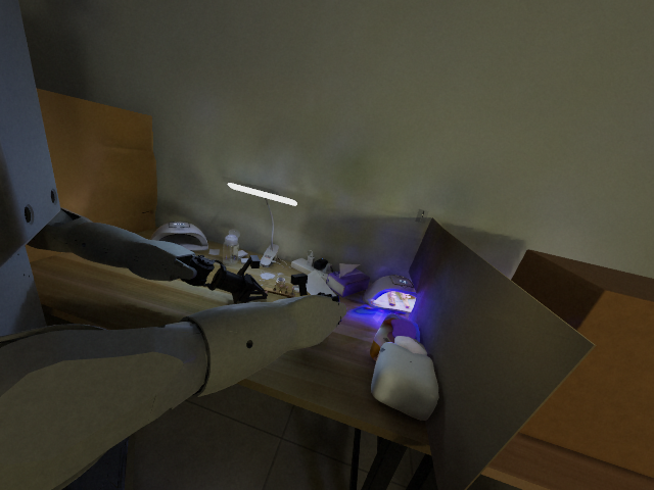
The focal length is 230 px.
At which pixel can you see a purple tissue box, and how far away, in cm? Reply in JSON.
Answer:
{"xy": [348, 284], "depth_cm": 87.0}

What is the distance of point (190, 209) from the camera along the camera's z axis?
111.0cm

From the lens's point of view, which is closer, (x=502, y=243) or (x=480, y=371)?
(x=480, y=371)

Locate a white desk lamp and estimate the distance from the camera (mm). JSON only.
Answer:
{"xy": [272, 255], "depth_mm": 1007}

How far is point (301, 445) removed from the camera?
104.6 centimetres

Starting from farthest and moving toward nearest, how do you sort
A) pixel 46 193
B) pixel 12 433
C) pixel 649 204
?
pixel 649 204, pixel 46 193, pixel 12 433

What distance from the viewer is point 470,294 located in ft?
1.576

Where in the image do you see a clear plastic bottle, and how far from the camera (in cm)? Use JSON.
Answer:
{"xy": [231, 249], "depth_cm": 90.8}

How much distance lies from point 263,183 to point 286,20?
1.872 feet

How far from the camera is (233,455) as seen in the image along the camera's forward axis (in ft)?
3.164

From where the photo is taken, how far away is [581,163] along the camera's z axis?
2.585 feet

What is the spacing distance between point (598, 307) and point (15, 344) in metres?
0.728

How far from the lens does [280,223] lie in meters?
1.050

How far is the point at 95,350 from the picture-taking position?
0.607 ft

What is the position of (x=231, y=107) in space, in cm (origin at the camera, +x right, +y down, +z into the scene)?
(-38.6, -55.6, 93.2)

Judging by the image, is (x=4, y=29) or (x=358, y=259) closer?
(x=4, y=29)

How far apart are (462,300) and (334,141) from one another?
714mm

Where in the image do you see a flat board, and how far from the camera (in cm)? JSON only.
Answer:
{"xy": [515, 334], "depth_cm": 33.4}

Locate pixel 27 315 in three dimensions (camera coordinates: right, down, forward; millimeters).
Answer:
(-603, 143, 463)

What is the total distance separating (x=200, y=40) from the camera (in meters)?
0.876

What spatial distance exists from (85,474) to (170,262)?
69.5 cm
